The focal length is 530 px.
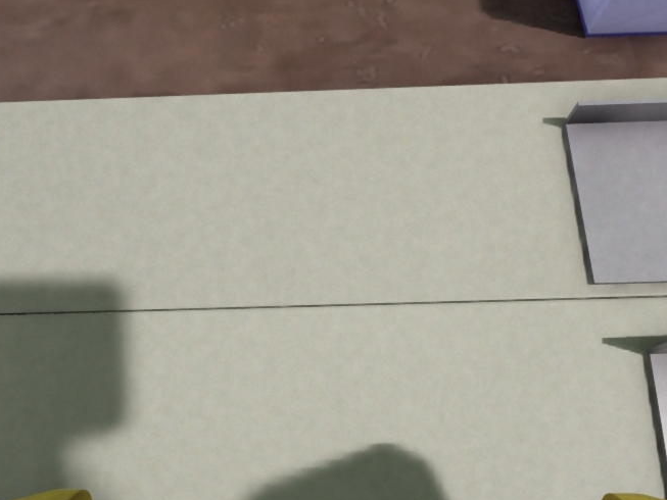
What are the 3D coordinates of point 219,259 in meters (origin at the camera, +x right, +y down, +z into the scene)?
(-0.034, 0.003, 0.158)

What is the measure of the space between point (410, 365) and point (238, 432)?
4.9cm

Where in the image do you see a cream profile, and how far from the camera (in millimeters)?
(444, 186), 167 millimeters

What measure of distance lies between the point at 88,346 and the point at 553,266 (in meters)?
0.136

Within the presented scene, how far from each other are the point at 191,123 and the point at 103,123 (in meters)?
0.030

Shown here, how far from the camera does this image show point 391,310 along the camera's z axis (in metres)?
0.152

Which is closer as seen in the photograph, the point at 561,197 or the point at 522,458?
the point at 522,458

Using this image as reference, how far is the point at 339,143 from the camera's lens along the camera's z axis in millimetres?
173

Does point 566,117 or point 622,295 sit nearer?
point 622,295

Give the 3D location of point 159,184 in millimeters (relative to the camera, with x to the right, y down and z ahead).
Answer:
(-55, -21, 168)

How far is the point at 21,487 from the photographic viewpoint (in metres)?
0.134

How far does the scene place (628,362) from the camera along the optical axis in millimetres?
146

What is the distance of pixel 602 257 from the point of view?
0.155 meters

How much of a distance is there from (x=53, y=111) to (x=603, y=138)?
181mm

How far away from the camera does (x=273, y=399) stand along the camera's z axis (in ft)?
0.467

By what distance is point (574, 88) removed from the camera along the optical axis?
0.181m

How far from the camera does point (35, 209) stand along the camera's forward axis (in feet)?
0.539

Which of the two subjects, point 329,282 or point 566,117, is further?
point 566,117
